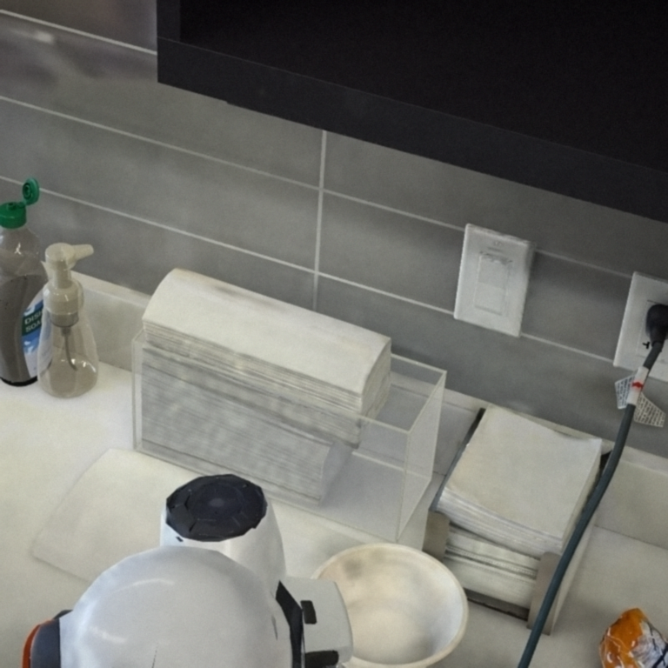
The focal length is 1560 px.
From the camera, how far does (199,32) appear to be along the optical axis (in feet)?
3.612

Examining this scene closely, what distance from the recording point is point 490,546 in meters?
1.497

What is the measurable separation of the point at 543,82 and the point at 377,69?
0.115m

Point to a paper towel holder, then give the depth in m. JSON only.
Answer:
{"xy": [293, 456], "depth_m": 1.587}

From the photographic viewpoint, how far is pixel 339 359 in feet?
4.995

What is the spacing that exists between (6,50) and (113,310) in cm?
30.9

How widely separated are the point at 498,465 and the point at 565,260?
207mm

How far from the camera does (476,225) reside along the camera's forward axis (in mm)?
1496

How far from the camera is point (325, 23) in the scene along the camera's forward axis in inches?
44.20

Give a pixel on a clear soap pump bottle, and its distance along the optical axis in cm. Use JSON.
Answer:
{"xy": [75, 364], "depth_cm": 170.8}

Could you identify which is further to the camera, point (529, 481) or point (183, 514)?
point (529, 481)

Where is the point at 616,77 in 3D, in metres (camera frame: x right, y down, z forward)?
(0.196, -0.178, 1.087)

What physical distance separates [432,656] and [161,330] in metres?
0.422

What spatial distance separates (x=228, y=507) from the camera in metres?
1.038

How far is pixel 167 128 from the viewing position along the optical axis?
62.04 inches

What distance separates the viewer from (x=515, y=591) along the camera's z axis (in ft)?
4.990

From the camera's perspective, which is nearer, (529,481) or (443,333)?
(529,481)

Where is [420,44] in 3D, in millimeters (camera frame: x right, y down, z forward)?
(61, -204, 1106)

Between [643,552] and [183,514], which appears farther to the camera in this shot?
[643,552]
